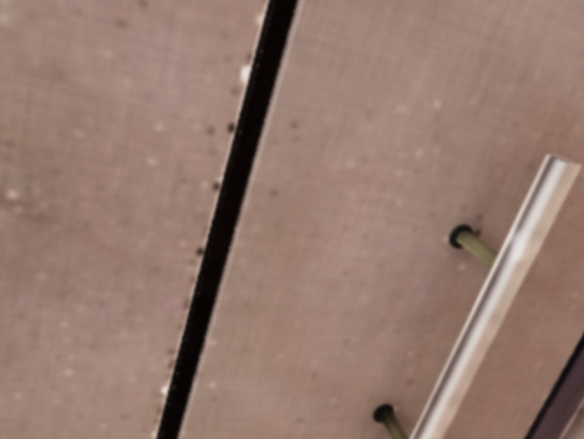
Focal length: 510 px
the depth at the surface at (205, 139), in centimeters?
17.1 centimeters
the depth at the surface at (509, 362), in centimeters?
27.0 centimeters
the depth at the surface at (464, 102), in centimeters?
19.5 centimeters
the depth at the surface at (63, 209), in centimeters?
16.7 centimeters
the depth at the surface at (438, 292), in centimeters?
23.3 centimeters
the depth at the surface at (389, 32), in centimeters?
17.5 centimeters
